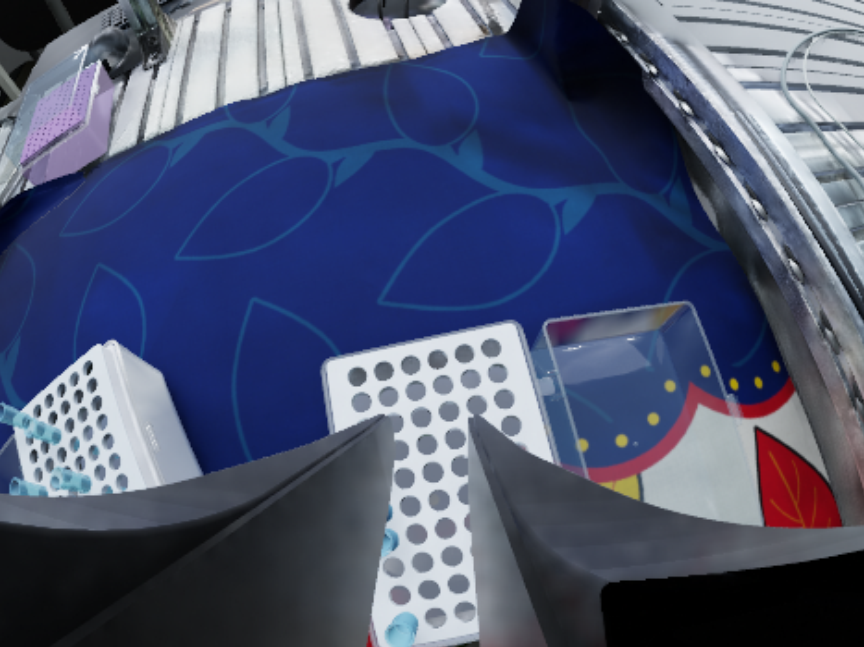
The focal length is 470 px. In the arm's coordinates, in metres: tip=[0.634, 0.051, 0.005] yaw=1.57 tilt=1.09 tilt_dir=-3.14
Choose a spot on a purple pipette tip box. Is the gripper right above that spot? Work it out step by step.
Purple pipette tip box: pixel (60, 141)
Where the gripper would land: (442, 465)
Gap right in the image ≈ -0.337 m
Gap up in the image ≈ 0.243 m
Image right, in the arm's axes = (cos(yaw), sin(yaw)) = (cos(1.57), sin(1.57)) = (0.001, 1.000)
Image up, in the arm's axes = (-sin(yaw), cos(yaw)) = (-1.000, 0.001)
Move = gap right × image right + gap up × image up = -0.337 × (0.001, 1.000) + 0.243 × (-1.000, 0.001) = (-0.243, -0.337) m
Target = tip + move = (0.634, 0.051) + (-0.243, -0.337) = (0.391, -0.286) m
Length of the move = √((-0.243)² + (-0.337)²) = 0.415 m
Lined up (within 0.02 m)? 0.415 ≥ 0.02, so no
